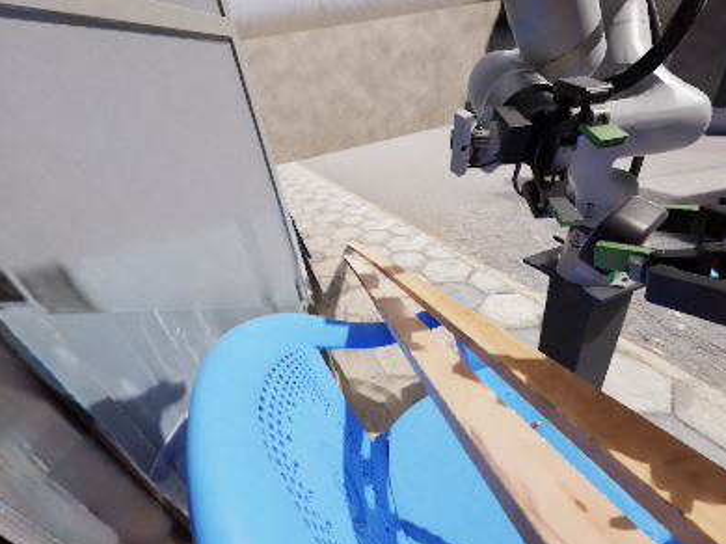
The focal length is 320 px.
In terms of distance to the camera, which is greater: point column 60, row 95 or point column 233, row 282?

point column 233, row 282

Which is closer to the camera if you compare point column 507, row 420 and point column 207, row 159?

point column 507, row 420

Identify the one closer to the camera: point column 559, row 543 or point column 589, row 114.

point column 559, row 543

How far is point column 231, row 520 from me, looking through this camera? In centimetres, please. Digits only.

19.8

